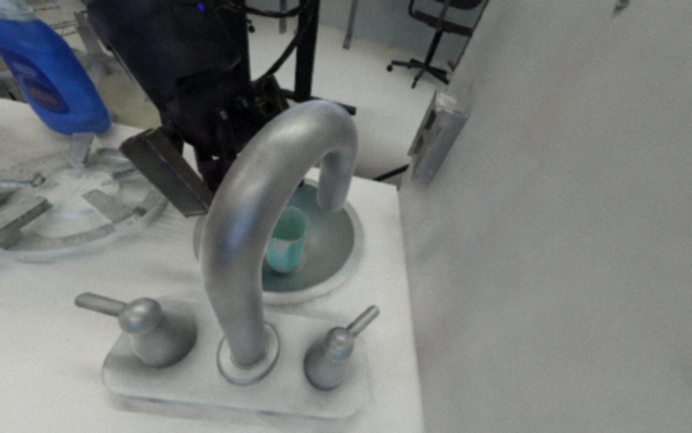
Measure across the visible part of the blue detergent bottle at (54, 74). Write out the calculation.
Actual size ≈ 6.6 cm
Endpoints: (22, 94), (78, 60)
Size in the image = √((78 − 22)² + (94 − 60)²) = 66 px
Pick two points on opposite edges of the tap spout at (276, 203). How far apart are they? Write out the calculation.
Actual size ≈ 8.7 cm
Endpoints: (216, 317), (332, 101)
Size in the image = √((332 − 216)² + (317 − 101)²) = 245 px
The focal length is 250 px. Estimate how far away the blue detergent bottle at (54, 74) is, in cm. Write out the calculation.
Depth = focal length × actual size / size in the image = 250 × 6.6 / 66 = 25.0 cm
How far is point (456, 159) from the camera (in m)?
0.193
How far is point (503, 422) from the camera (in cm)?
10.7
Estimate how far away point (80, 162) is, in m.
0.223
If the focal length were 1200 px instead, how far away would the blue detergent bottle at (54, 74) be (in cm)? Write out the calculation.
Depth = focal length × actual size / size in the image = 1200 × 6.6 / 66 = 120.0 cm
